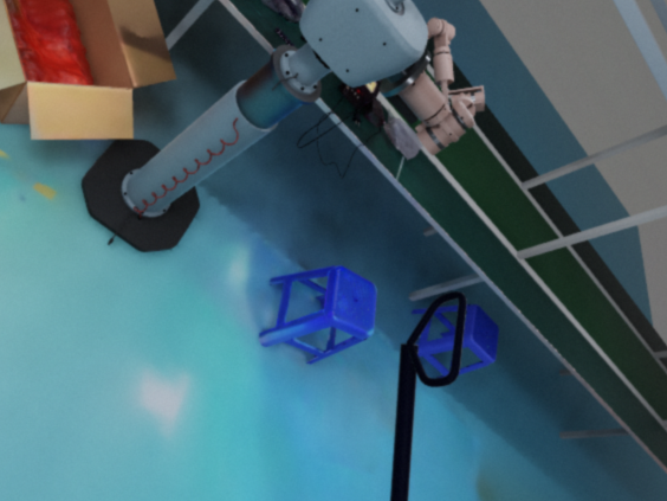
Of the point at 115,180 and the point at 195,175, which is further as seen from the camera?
the point at 115,180

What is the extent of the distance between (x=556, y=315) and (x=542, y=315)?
18.9cm

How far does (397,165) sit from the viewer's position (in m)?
2.219

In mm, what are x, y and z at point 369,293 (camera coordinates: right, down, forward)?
(167, 192, 2357)

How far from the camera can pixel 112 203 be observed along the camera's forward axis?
2.046 m

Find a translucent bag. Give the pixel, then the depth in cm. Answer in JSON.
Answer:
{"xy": [402, 140], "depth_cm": 223.2}

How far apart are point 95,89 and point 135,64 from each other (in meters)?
0.200

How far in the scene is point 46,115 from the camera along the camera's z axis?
175.2cm

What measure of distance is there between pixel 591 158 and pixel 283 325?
191.4cm

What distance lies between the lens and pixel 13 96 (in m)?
1.763

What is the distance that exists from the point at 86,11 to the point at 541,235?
261.7cm

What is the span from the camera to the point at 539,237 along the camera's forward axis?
309.0 centimetres

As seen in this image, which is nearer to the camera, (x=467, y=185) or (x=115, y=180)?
(x=115, y=180)

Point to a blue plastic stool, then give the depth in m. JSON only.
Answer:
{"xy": [338, 294], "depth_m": 2.213}

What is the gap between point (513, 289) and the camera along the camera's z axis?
264.8 cm

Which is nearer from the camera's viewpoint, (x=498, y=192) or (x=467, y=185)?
(x=467, y=185)

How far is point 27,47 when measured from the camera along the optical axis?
1.882 metres

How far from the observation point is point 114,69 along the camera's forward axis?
2.021 meters

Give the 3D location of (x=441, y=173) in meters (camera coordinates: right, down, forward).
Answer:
(0.520, -0.368, 2.468)
